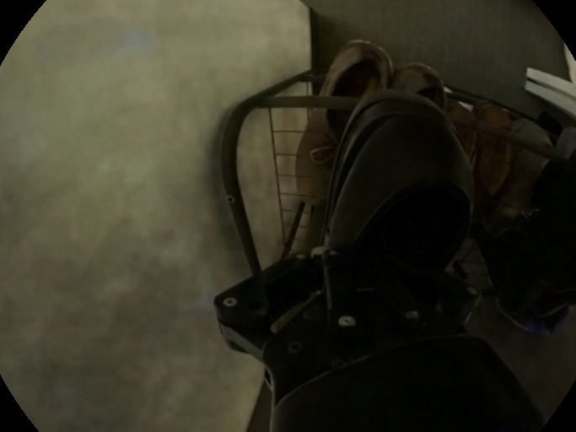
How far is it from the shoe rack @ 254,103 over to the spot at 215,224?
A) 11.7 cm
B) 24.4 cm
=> A
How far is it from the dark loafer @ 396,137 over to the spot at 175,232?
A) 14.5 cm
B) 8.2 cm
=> A
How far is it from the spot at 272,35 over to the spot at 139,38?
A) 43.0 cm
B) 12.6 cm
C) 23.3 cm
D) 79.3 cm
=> C
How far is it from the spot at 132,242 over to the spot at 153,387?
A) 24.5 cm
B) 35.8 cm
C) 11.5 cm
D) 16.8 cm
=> C
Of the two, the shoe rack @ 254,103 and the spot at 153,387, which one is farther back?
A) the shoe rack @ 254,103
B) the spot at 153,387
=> A
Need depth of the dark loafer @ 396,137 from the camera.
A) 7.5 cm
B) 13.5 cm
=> A
